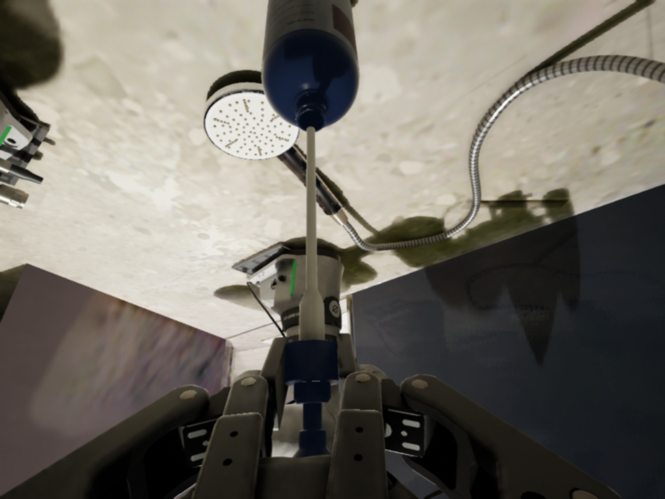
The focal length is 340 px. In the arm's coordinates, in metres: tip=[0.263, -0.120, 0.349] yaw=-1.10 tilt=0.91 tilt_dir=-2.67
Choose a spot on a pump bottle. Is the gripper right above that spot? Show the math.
Pump bottle: pixel (323, 93)
Going straight down, the gripper lands at: (309, 4)
Gap right in the image ≈ 0.009 m
Gap up in the image ≈ 0.016 m (as if seen from straight overhead; perspective puts the point's pixel below the landing spot)
Image right, in the arm's axes = (cos(yaw), sin(yaw)) = (cos(-1.10), sin(-1.10)) = (0.454, -0.891)
Image up, in the arm's axes = (-sin(yaw), cos(yaw)) = (0.891, 0.454)
Move = gap right × image right + gap up × image up = 0.009 × (0.454, -0.891) + 0.016 × (0.891, 0.454) = (0.018, -0.001) m
New position = tip + move = (0.263, -0.120) + (0.018, -0.001) = (0.281, -0.121) m
Distance to move = √(0.018² + (-0.001)²) = 0.018 m
Lined up (within 0.02 m)? 0.018 < 0.02, so yes
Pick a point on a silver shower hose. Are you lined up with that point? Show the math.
Silver shower hose: pixel (614, 62)
Going straight down, the gripper lands at: (309, 4)
Gap right in the image ≈ 0.280 m
Gap up in the image ≈ -0.032 m
Image right, in the arm's axes = (cos(yaw), sin(yaw)) = (cos(-1.10), sin(-1.10)) = (0.454, -0.891)
Image up, in the arm's axes = (-sin(yaw), cos(yaw)) = (0.891, 0.454)
Move = gap right × image right + gap up × image up = 0.280 × (0.454, -0.891) + (-0.032) × (0.891, 0.454) = (0.099, -0.264) m
New position = tip + move = (0.263, -0.120) + (0.099, -0.264) = (0.362, -0.384) m
Distance to move = √(0.099² + (-0.264)²) = 0.282 m
Lined up (within 0.02 m)? 0.282 ≥ 0.02, so no
